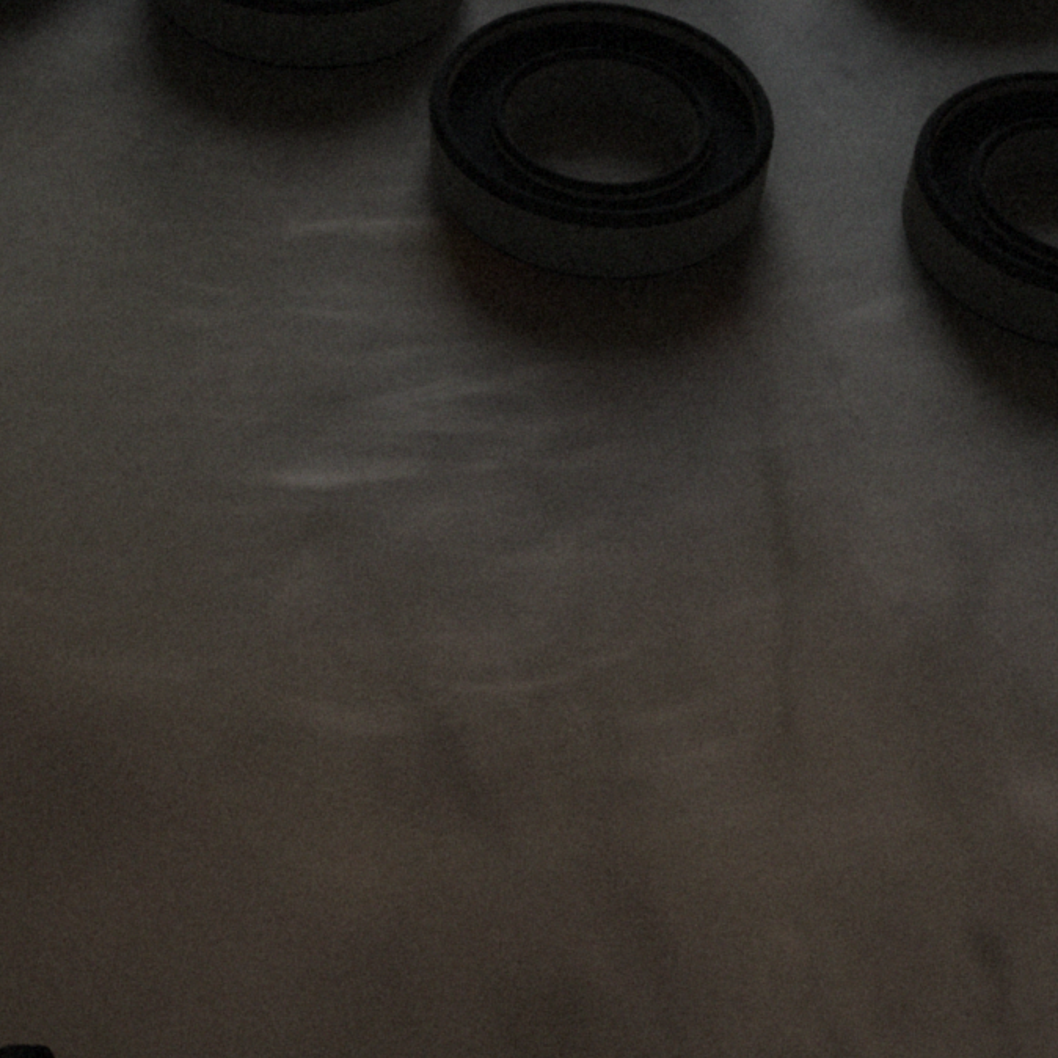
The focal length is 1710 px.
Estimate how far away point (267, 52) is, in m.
0.38
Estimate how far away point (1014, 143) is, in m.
0.38
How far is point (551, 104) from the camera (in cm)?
38.6
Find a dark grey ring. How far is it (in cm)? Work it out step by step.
Pixel: (616, 244)
Endpoints: (430, 140), (773, 140)
Apparent size = 773 - 430 = 343 px
Real size: about 7.2 cm
Distance = focal length * real size / apparent size = 1710 * 7.2 / 343 = 35.9 cm
